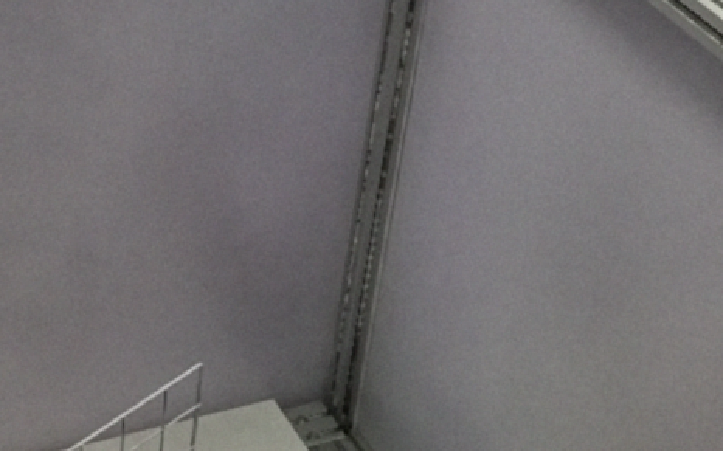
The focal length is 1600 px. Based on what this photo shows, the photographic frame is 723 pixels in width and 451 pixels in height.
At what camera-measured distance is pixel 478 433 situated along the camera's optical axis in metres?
1.721

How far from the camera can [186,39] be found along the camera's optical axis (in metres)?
1.582

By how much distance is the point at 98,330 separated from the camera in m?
1.743

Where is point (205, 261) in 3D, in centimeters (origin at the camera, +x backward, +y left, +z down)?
(-175.9, 17.1, 3.9)

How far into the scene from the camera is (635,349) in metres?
1.438

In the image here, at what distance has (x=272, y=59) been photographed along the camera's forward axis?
64.80 inches

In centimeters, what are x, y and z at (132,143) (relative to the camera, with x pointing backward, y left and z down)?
(-162.2, 23.0, -8.3)

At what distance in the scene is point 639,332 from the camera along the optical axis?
1.428 m

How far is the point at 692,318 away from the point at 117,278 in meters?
0.650

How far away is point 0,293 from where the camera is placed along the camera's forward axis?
165.0 cm

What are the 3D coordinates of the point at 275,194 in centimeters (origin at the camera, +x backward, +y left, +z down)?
(-175.2, 9.4, -3.4)

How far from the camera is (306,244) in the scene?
1.818 meters

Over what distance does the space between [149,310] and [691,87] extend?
70.8cm

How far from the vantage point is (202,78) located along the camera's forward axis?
1.617 m

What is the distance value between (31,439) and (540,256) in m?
0.629
